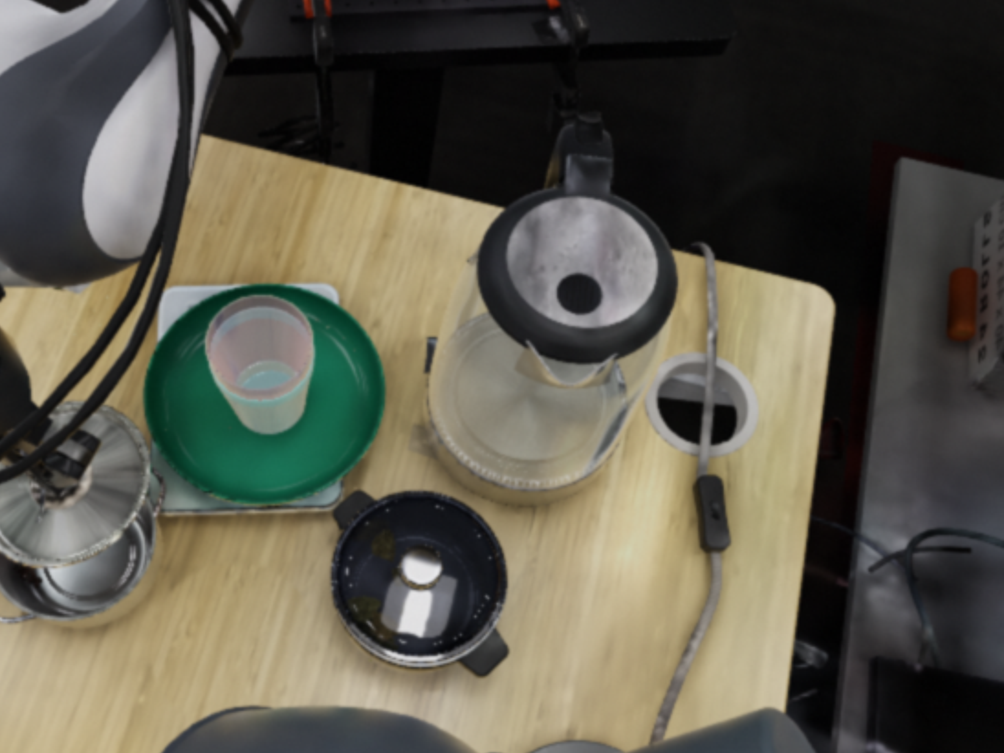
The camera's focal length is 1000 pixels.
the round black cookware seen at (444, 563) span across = 4.8 inches.
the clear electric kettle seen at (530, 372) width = 5.4 inches.
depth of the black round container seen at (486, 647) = 27.4 inches.
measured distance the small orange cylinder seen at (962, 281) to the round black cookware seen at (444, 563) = 55.4 inches.
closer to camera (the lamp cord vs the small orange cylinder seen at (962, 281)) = The lamp cord.
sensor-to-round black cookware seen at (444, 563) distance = 27.4 inches.
